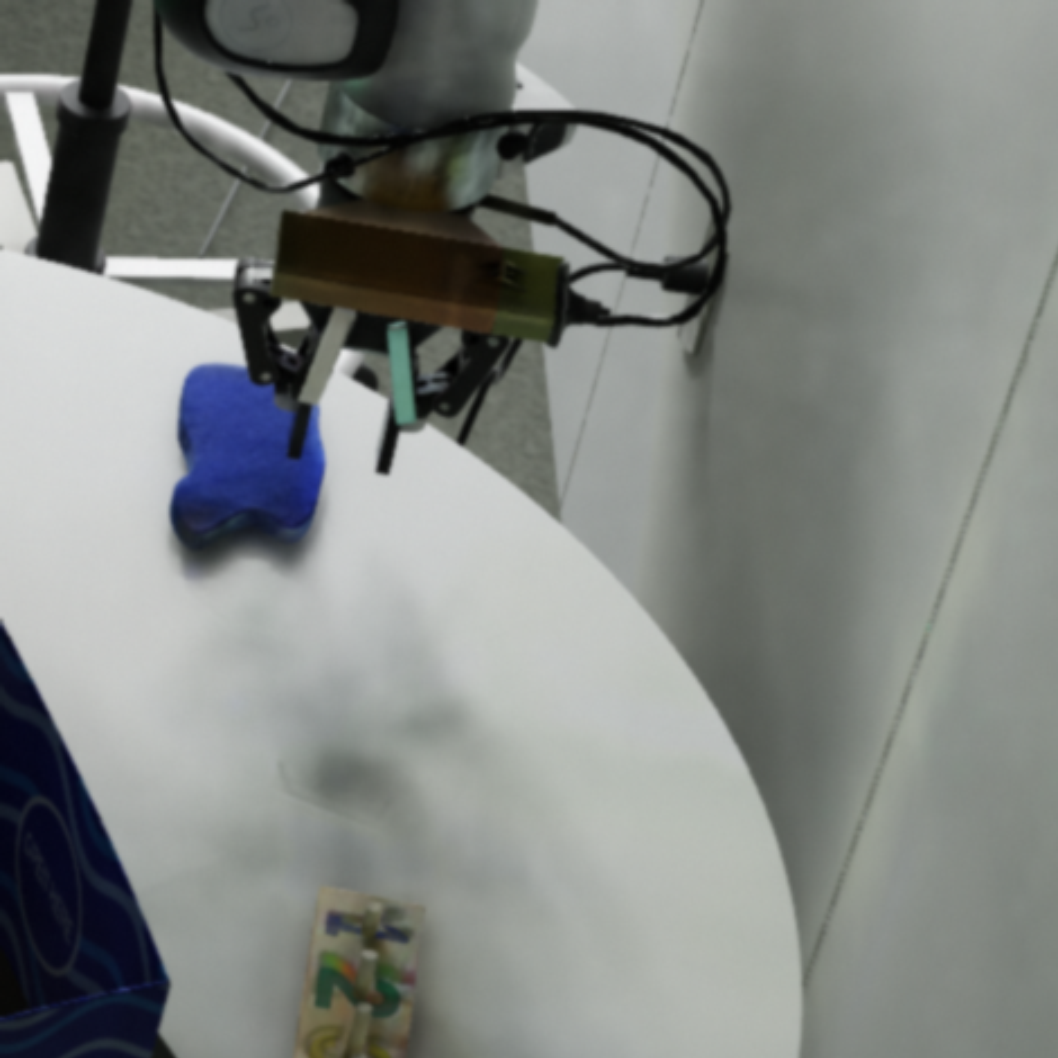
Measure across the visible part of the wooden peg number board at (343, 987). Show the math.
True size ≈ 5.0 cm
Endpoints: (304, 982), (413, 998)
Size in the image = √((413 − 304)² + (998 − 982)²) = 110 px
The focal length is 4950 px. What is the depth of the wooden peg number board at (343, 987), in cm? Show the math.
Distance = focal length × true size ÷ size in the image = 4950 × 5.0 ÷ 110 = 225.0 cm
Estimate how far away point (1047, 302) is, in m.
2.858
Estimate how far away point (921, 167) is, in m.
3.179
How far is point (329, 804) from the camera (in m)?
2.320
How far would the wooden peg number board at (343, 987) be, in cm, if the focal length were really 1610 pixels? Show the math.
Distance = focal length × true size ÷ size in the image = 1610 × 5.0 ÷ 110 = 73.2 cm
